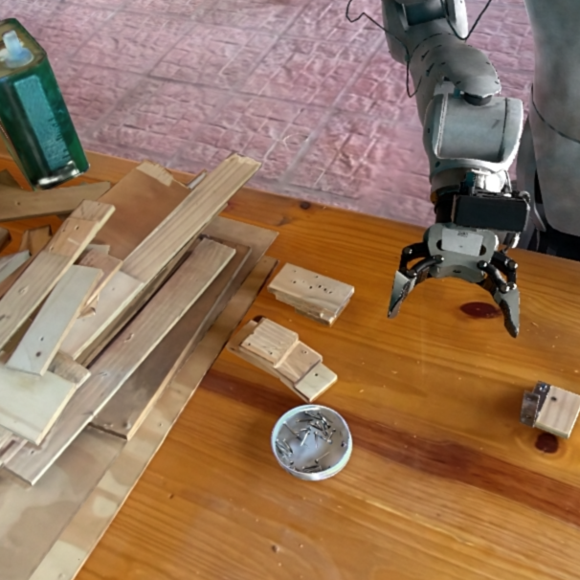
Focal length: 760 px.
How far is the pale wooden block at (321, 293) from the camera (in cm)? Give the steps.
Real span ≈ 10.3 cm
Edge pixels: (276, 275), (346, 303)
Span in the image = √((346 - 276)² + (303 - 275)²) = 75 px
Distance from the camera = focal length × real span / span in the image = 760 × 10.3 / 75 = 104.4 cm
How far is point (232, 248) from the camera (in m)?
1.068
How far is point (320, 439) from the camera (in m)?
0.860
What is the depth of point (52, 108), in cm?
118.0
